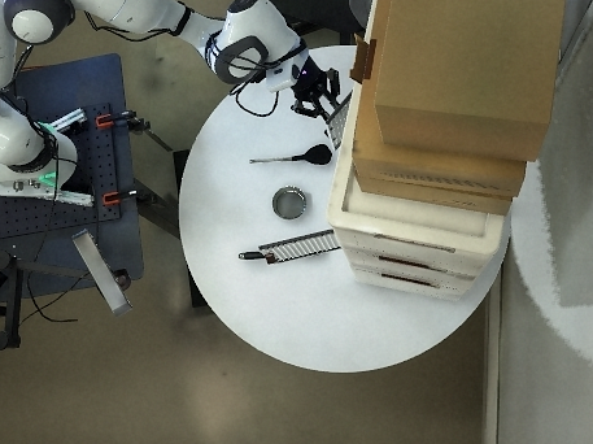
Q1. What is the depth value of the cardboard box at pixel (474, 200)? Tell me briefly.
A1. Roughly 1.26 metres.

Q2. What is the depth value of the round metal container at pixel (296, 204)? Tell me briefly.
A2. Roughly 2.22 metres.

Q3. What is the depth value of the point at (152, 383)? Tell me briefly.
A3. Roughly 2.91 metres.

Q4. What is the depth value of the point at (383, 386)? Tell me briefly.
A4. Roughly 2.81 metres.

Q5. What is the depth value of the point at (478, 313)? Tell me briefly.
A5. Roughly 2.82 metres.

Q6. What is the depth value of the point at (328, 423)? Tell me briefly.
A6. Roughly 2.81 metres.

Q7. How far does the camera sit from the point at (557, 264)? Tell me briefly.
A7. About 1.46 metres from the camera.

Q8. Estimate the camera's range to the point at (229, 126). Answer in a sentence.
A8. It's roughly 2.29 metres from the lens.

